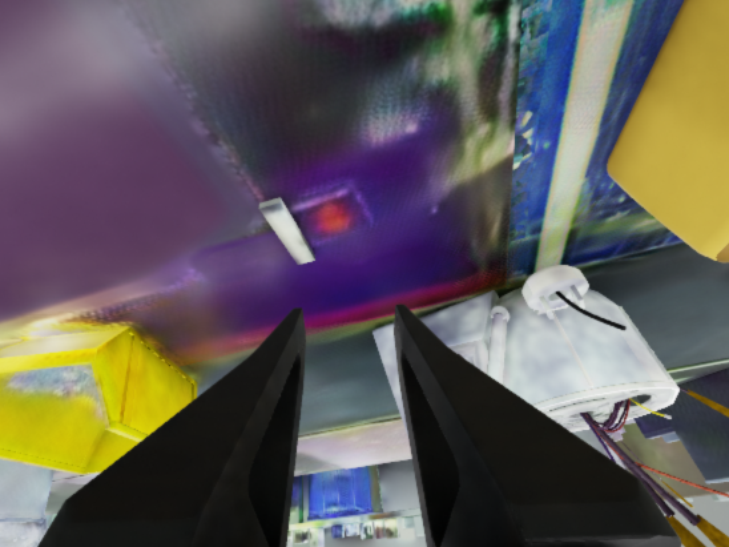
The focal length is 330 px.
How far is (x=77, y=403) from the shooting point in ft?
1.034

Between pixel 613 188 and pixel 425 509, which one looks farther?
pixel 613 188

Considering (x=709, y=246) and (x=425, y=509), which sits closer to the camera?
(x=425, y=509)

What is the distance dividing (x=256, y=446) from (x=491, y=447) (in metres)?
0.041

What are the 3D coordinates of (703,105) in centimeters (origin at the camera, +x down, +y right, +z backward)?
(-6.8, 13.3, -13.5)

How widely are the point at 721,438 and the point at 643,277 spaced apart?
0.479 m

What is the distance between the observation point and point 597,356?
0.219 m

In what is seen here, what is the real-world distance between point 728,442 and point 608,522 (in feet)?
2.543

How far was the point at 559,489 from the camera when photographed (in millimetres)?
46

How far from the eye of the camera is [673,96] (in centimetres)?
14.5

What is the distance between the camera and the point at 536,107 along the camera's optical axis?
0.525ft

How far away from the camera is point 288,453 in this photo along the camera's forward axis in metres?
0.093

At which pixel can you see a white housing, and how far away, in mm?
(562, 338), 230 mm

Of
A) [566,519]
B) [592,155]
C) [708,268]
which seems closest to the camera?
[566,519]

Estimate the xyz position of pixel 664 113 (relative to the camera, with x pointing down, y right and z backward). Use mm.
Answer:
(-72, 131, -151)

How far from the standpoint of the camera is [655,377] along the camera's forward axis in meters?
0.214

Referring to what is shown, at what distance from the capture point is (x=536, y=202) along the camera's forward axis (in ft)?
0.700

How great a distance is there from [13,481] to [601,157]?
78.0 centimetres

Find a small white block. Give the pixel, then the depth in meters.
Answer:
(305, 253), 0.218 meters
